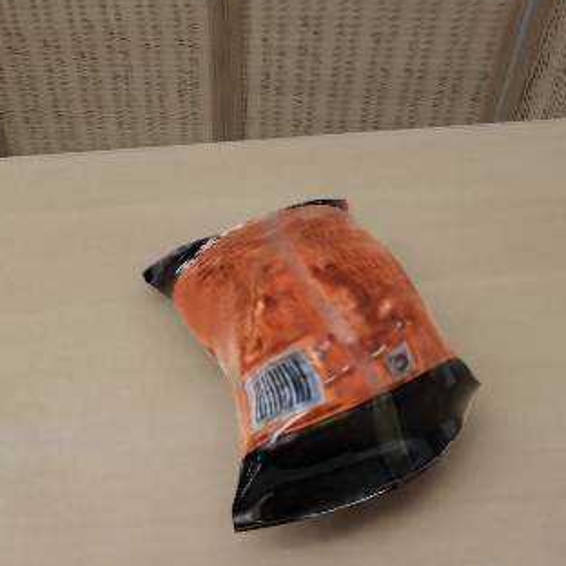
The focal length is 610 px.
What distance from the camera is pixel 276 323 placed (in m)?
0.219

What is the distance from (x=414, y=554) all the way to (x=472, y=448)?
0.055m

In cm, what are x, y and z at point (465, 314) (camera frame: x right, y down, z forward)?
(8.9, 1.7, 31.3)

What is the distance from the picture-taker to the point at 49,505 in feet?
0.716

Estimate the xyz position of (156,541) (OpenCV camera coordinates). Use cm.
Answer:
(-4.6, 9.4, 20.9)

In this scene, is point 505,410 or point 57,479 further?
point 505,410

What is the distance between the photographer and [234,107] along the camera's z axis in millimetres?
1199

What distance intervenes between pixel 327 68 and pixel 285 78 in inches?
2.97

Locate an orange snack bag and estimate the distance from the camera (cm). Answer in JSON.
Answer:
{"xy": [358, 380], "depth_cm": 19.7}

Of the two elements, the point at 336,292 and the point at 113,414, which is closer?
the point at 336,292

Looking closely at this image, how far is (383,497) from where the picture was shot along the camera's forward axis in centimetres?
22.9

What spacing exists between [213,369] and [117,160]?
21.5 cm

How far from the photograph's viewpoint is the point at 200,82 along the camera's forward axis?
3.828 feet

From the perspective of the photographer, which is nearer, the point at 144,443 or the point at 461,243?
the point at 144,443

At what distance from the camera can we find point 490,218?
381 millimetres

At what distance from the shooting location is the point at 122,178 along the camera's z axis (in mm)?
411

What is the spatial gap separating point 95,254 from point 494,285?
0.217 meters

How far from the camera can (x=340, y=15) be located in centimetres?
109.3
